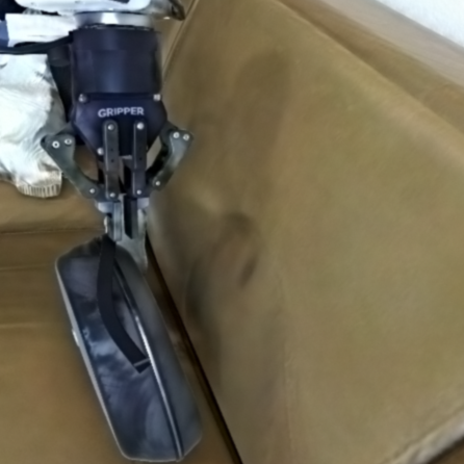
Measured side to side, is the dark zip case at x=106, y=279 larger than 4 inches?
no
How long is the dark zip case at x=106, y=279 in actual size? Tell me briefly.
Best guess, 9.6 inches.
